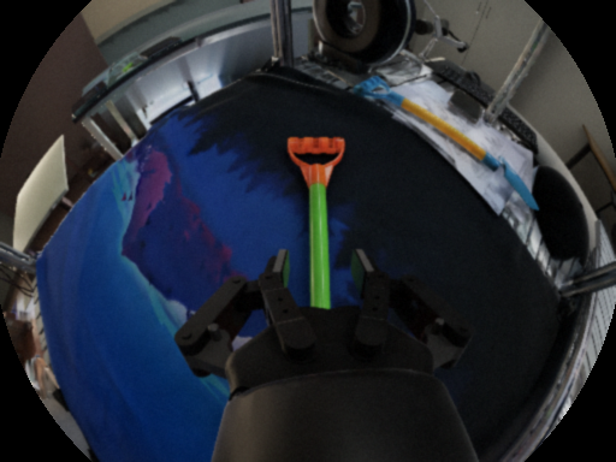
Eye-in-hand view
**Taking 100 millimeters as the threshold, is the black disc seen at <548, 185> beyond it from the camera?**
Yes

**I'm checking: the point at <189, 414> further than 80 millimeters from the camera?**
Yes

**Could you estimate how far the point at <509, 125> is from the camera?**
359 millimeters

